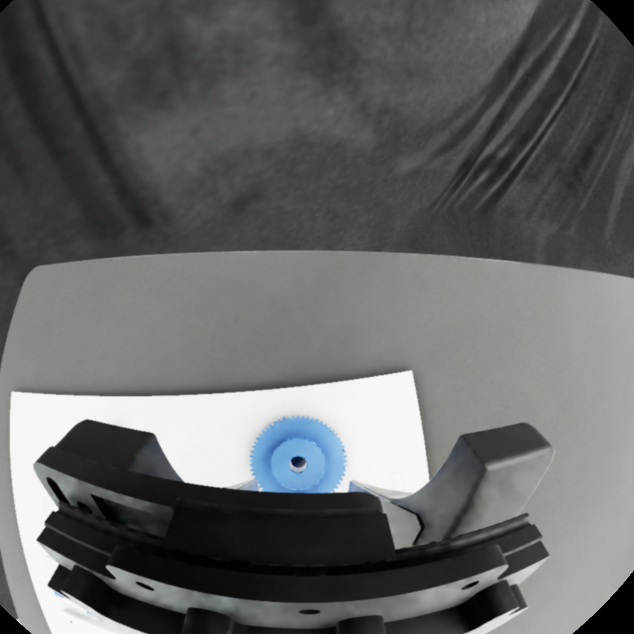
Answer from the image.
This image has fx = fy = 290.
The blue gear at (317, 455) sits 6.4 in from the camera.
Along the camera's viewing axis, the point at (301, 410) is 7.6 in out.
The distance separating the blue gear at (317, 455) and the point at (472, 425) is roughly 5.1 in.
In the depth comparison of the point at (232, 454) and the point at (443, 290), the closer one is the point at (232, 454).
